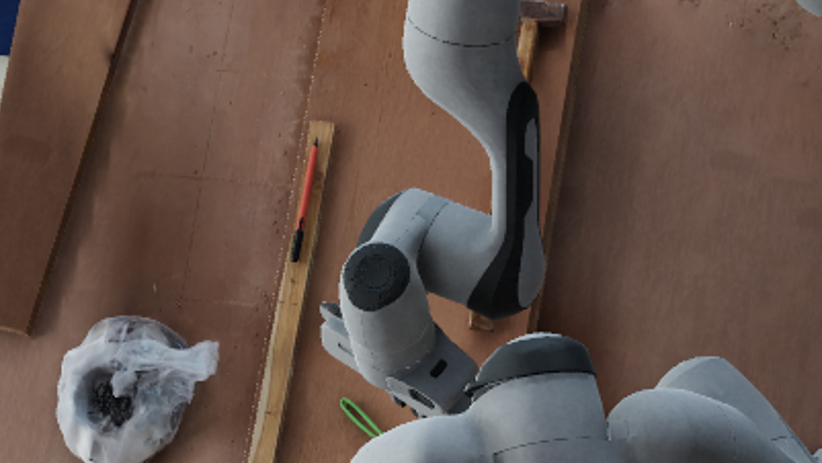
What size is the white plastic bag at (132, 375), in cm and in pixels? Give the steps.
Actual size ≈ 18.1 cm
Endpoints: (78, 458), (166, 326)
Size in the image = √((166 - 78)² + (458 - 326)²) = 159 px
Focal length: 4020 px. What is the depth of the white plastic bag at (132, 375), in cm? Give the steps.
Depth = focal length · actual size / size in the image = 4020 · 18.1 / 159 = 457.6 cm
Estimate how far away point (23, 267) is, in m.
4.675
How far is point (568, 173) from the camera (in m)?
4.488
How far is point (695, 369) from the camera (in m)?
3.966
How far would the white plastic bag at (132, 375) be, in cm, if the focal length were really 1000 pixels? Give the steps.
Depth = focal length · actual size / size in the image = 1000 · 18.1 / 159 = 113.8 cm
